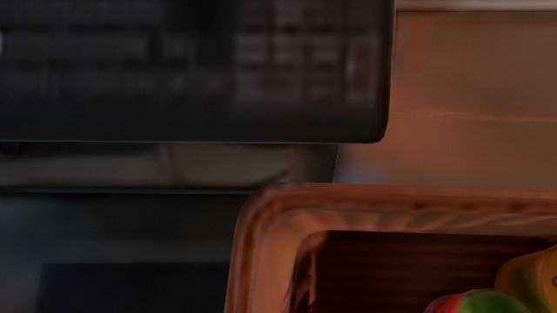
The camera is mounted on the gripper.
**In this picture, how far from the camera is pixel x=333, y=241? (in inches) Just the number.**
16.9

**distance from camera to pixel x=42, y=131? (in inches) Just the number.**
9.7

**Which is further off, pixel x=139, y=160 or pixel x=371, y=89?**
pixel x=139, y=160

